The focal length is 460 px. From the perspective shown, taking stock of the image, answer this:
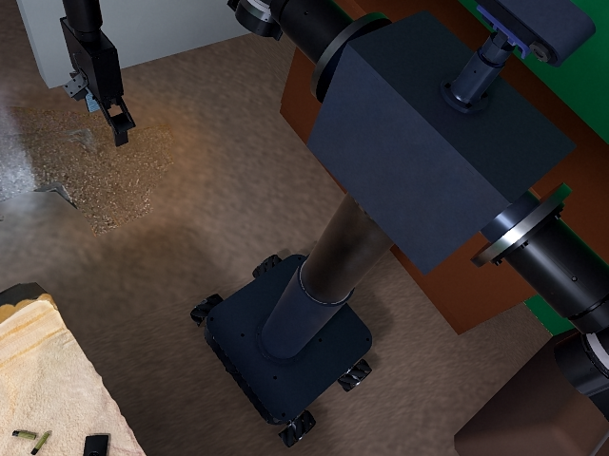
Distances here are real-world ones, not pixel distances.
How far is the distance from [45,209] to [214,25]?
4.501ft

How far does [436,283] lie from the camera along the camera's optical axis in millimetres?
2107

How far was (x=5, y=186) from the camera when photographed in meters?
1.983

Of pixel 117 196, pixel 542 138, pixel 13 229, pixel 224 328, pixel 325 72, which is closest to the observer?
pixel 542 138

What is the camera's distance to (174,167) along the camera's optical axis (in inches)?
88.00

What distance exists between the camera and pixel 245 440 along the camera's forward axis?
1741 millimetres

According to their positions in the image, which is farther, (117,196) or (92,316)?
(117,196)

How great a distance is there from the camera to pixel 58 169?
6.829 feet

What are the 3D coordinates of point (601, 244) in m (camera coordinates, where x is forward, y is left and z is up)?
(1.452, -0.937, -0.052)

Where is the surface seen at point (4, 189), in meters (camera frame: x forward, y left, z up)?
(1.976, 1.287, 0.165)

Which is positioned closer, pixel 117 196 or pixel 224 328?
pixel 224 328

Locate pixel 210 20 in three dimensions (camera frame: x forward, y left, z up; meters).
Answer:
(2.550, 0.519, 1.151)

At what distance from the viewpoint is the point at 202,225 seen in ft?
6.966

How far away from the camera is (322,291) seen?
43.63 inches

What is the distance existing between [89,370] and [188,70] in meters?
1.956

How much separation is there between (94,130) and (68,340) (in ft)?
4.851

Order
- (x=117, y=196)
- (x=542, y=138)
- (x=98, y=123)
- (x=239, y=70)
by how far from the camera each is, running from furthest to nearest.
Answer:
1. (x=239, y=70)
2. (x=98, y=123)
3. (x=117, y=196)
4. (x=542, y=138)

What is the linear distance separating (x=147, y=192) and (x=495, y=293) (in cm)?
157.6

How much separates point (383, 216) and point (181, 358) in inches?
53.04

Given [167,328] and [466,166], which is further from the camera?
[167,328]

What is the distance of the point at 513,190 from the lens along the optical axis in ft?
1.866

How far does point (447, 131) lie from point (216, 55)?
2.353 meters

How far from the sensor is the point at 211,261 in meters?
2.050
